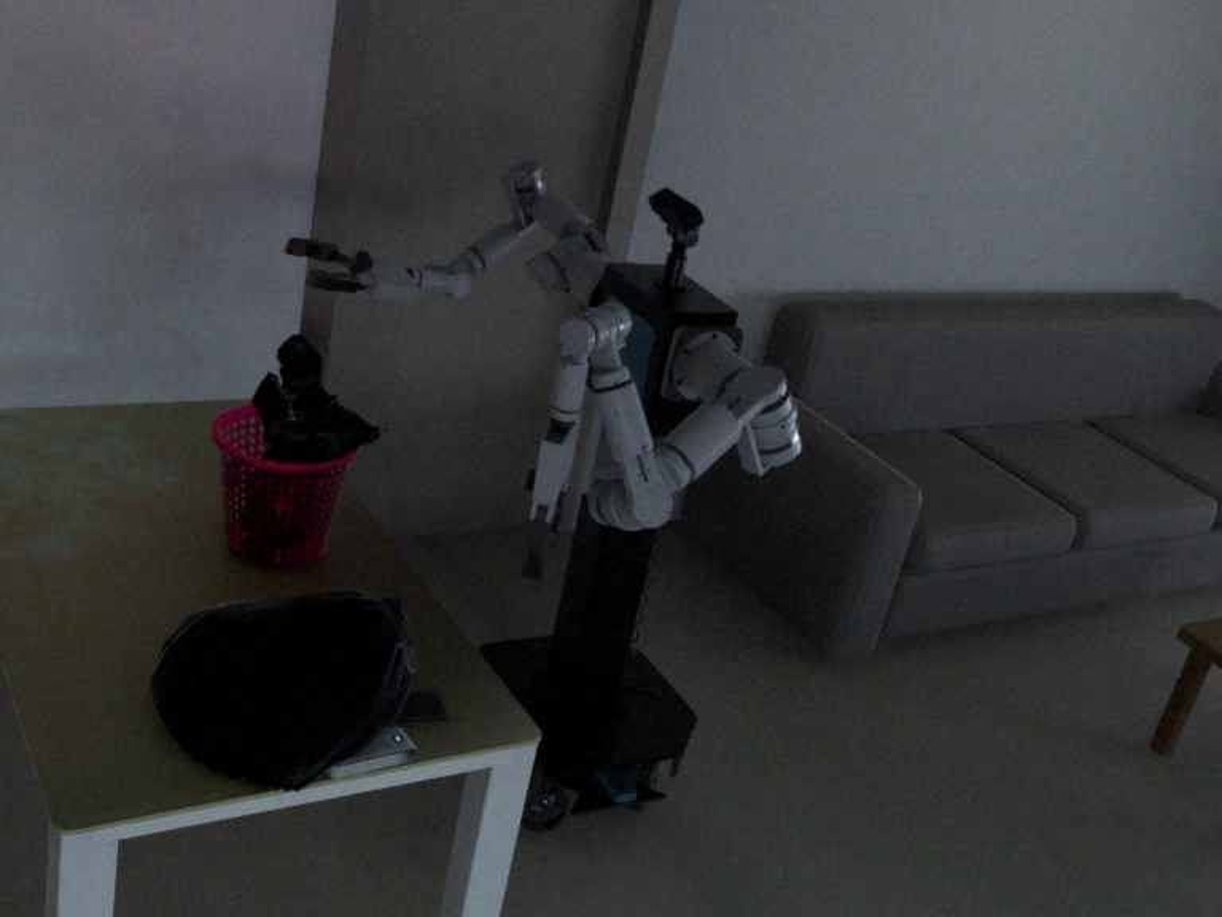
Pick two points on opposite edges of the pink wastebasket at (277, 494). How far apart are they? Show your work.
True size ~ 22.5 cm
Edges: (221, 474), (333, 514)
Size in the image = sqrt((333 - 221)**2 + (514 - 474)**2) = 119 px
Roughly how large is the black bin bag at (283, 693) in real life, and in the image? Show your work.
True size ~ 40.5 cm
Edges: (156, 709), (413, 677)
Size in the image = sqrt((413 - 156)**2 + (709 - 677)**2) = 259 px
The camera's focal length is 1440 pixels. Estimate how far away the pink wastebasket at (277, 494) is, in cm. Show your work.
Depth = focal length * true size / size in the image = 1440 * 22.5 / 119 = 272.3 cm
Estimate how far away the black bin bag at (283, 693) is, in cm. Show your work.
Depth = focal length * true size / size in the image = 1440 * 40.5 / 259 = 225.2 cm
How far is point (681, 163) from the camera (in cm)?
433.2
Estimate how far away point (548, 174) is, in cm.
418.7
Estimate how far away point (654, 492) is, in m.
2.514
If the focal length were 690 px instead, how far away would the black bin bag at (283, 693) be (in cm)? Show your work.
Depth = focal length * true size / size in the image = 690 * 40.5 / 259 = 107.9 cm
